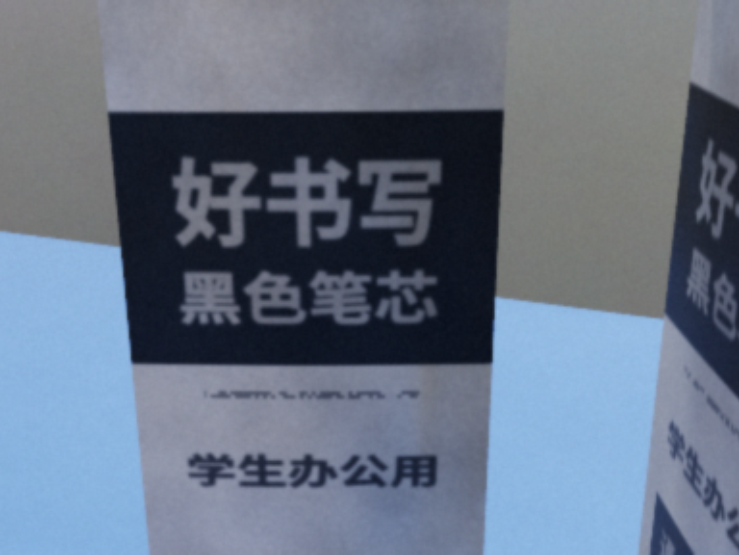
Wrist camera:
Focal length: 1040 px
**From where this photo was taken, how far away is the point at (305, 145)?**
around 11.5 cm

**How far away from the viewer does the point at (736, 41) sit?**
around 11.5 cm

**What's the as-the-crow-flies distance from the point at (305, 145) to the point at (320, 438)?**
around 3.7 cm

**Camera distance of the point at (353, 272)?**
around 12.1 cm

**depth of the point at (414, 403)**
around 12.7 cm

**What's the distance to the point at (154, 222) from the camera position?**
around 11.9 cm

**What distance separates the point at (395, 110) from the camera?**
around 11.4 cm

